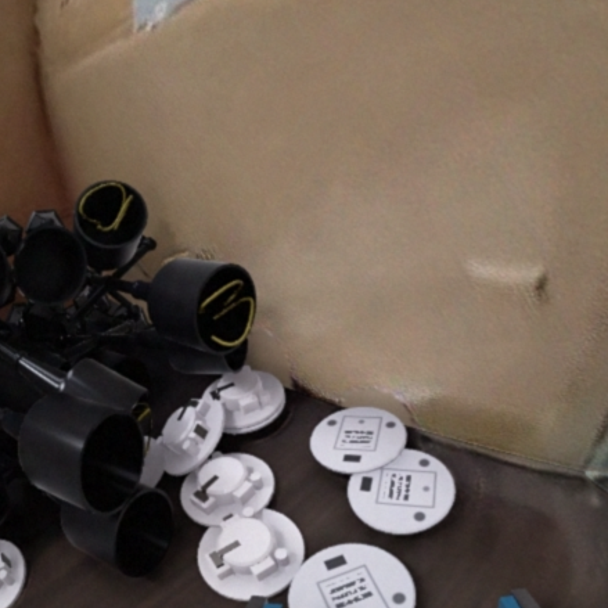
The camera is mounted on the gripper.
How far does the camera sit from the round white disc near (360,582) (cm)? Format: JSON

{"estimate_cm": 11.9}

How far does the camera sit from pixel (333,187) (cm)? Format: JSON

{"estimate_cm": 13.7}

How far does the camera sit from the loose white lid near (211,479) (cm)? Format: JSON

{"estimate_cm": 16.1}

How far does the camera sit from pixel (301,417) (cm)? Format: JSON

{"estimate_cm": 20.3}

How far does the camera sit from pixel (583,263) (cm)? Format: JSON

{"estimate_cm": 10.3}

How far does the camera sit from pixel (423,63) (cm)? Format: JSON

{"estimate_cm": 9.9}

